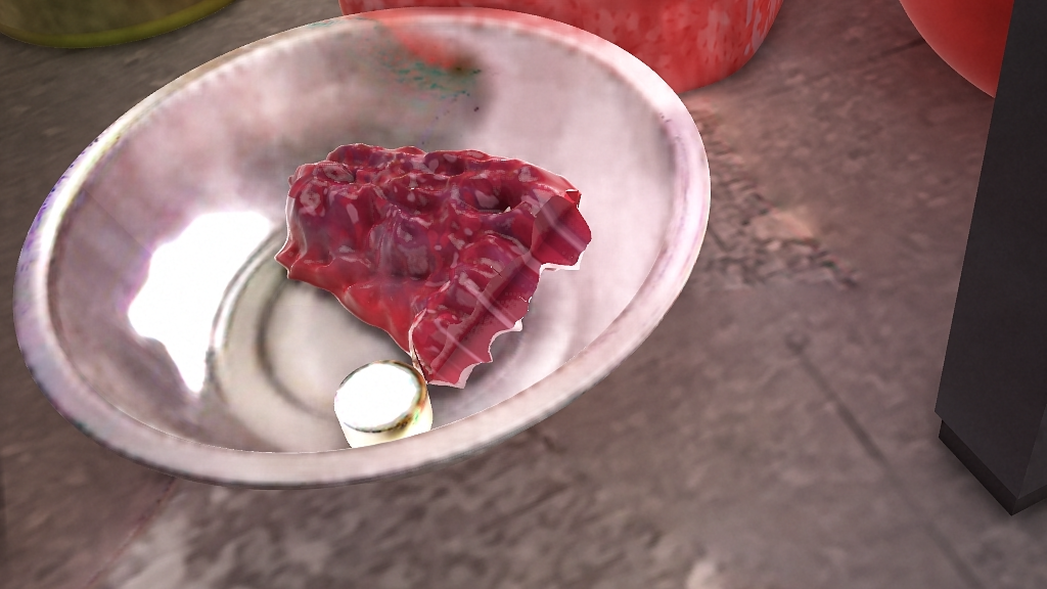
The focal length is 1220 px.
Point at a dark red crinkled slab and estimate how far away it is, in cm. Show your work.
Location: (354, 225)
Edge pixels: (360, 319), (486, 153)
Apparent size = √((486 - 360)² + (319 - 153)²) = 208 px
Physical size ≈ 11.3 cm
Distance = focal length · physical size / apparent size = 1220 · 11.3 / 208 = 66.3 cm
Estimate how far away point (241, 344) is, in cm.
67.0
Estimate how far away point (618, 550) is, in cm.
55.4
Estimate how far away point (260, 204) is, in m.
0.725
